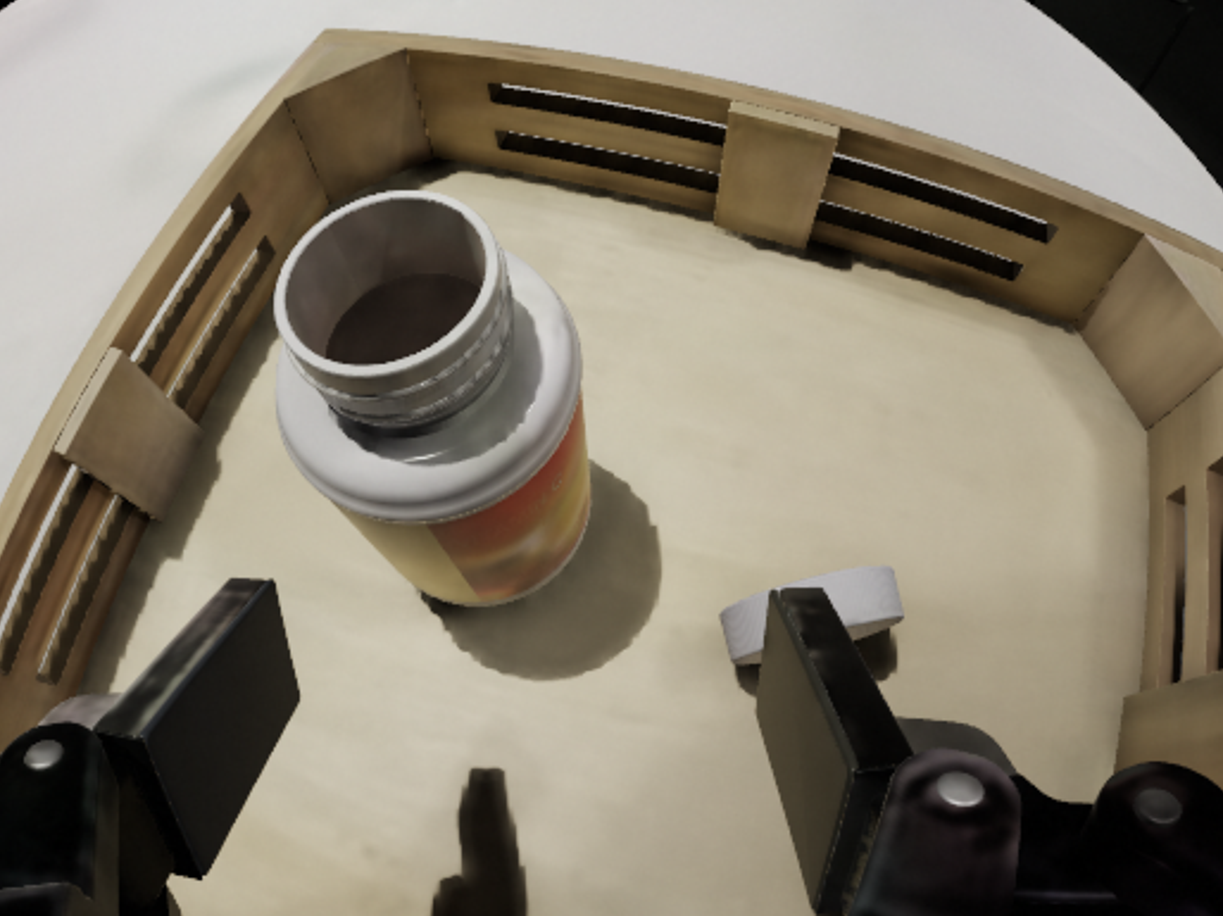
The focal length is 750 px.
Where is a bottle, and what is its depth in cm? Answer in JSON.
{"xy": [403, 408], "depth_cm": 10.6}
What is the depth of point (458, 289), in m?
0.152
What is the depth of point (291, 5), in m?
0.306
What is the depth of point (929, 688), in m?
0.167
